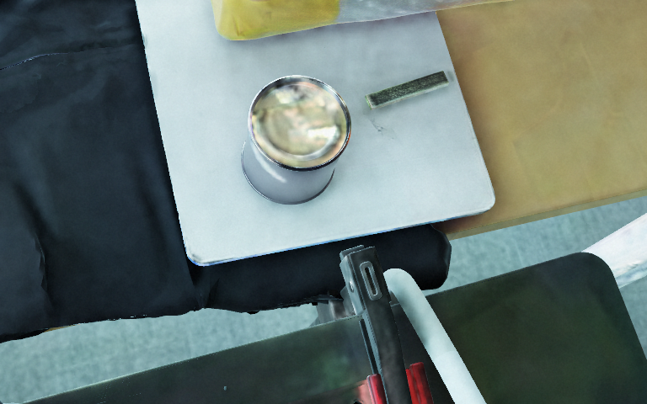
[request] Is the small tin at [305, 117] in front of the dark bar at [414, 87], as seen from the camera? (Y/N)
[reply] Y
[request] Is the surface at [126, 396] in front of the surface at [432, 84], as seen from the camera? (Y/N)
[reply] Y
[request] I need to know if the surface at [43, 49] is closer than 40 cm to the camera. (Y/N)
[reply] N
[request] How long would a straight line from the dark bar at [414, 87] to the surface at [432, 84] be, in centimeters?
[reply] about 1.3 cm
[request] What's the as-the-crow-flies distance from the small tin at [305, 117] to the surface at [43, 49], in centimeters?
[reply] about 17.8 cm
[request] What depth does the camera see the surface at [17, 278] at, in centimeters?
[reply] about 46.6 cm
